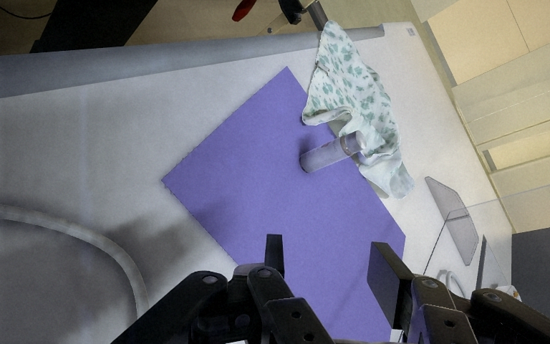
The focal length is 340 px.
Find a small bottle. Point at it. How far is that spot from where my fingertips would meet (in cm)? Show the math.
Where the fingertips would meet: pixel (324, 255), depth ≈ 16.7 cm
Small bottle: pixel (314, 158), depth ≈ 38.1 cm
Forward = object depth - fingertip depth = 38.1 - 16.7 = 21.4 cm
Right of the fingertips ≈ 2.0 cm
Down from the fingertips ≈ -5.6 cm
Straight-line distance = √(forward² + right² + down²) = √(21.4² + 2.0² + (-5.6)²) = 22.2 cm
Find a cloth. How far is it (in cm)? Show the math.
Pixel: (362, 99)
Opposite edges: (315, 65), (412, 189)
Span in the image = √((412 - 315)² + (189 - 65)²) = 157 px
Physical span ≈ 24.8 cm
Distance from the camera = focal length · physical span / span in the image = 340 · 24.8 / 157 = 53.7 cm
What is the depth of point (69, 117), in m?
0.231
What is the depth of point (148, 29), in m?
1.247
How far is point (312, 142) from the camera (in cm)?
43.2
